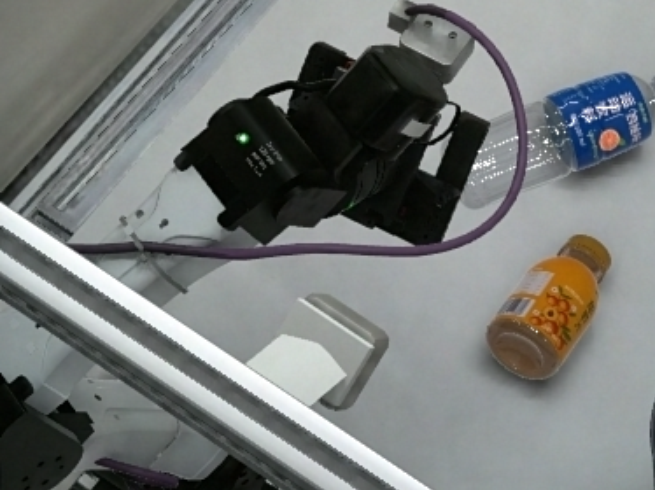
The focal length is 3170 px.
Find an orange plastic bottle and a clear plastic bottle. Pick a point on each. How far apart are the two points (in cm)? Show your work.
Orange plastic bottle: at (535, 349), depth ≈ 244.8 cm
Clear plastic bottle: at (578, 118), depth ≈ 253.2 cm
Gap across the image ≈ 18.5 cm
Depth gap = 253.2 - 244.8 = 8.4 cm
Total distance = √(gap across the image² + depth gap²) = √(18.5² + 8.4²) = 20.3 cm
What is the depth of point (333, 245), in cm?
200.0
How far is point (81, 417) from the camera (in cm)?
211.1
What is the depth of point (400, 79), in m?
2.04
